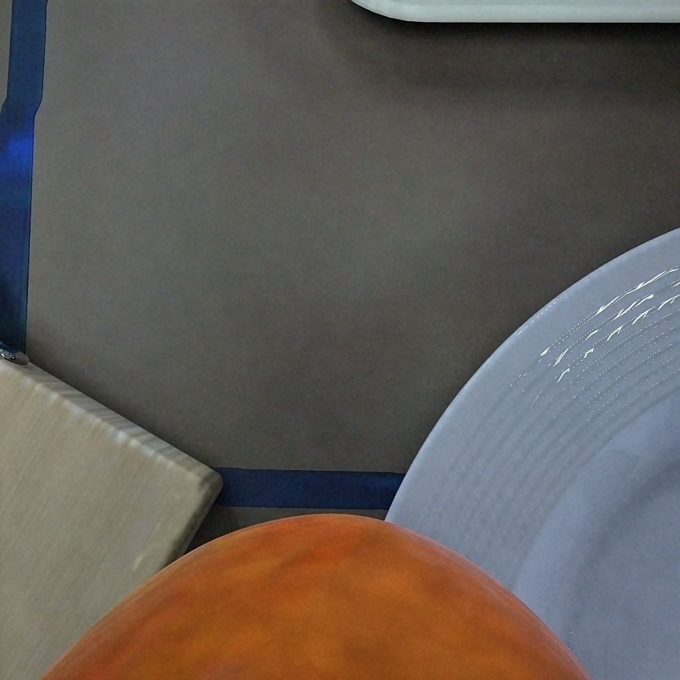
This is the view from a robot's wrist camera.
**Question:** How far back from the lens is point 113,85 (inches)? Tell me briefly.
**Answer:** Maybe 7.1 in.

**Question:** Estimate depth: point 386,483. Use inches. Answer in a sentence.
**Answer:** I'd estimate 6.8 in.

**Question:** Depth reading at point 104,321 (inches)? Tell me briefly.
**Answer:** Somewhere near 6.9 in.

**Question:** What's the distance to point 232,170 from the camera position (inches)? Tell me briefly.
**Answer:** About 7.0 in from the camera.

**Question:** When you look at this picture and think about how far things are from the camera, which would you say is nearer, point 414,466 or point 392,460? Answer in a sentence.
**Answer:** The closer one is point 414,466.

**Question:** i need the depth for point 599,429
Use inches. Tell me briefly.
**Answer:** 5.6 in.

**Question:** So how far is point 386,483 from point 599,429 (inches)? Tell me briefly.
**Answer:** 2.2 in or so.

